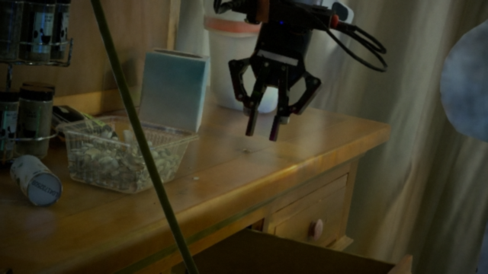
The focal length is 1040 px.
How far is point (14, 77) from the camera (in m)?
1.605
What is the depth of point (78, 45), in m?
1.774
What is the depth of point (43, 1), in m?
1.322
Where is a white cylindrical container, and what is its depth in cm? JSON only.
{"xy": [45, 187], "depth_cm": 120.6}
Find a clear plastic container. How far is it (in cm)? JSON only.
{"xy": [80, 132], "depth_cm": 132.6}
